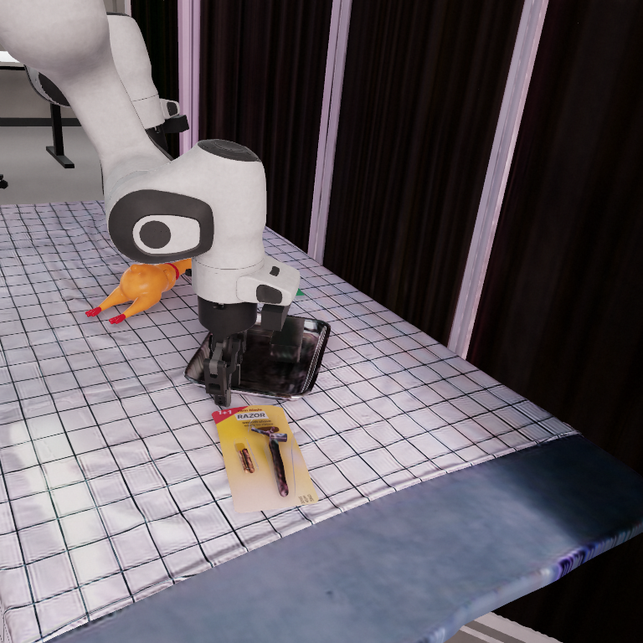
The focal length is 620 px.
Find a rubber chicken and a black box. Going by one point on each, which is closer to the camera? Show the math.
Rubber chicken: at (142, 289), depth ≈ 106.9 cm
Black box: at (284, 352), depth ≈ 95.2 cm
Comparison: 95.2 < 106.9
Answer: black box
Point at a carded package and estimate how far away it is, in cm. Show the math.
Pixel: (264, 473)
Edge pixels: (225, 466), (299, 448)
Apparent size = √((299 − 225)² + (466 − 448)²) = 76 px
True size ≈ 9.5 cm
Depth = focal length × true size / apparent size = 620 × 9.5 / 76 = 77.5 cm
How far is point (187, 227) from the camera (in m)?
0.662
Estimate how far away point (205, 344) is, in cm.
95.2
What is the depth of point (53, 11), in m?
0.527
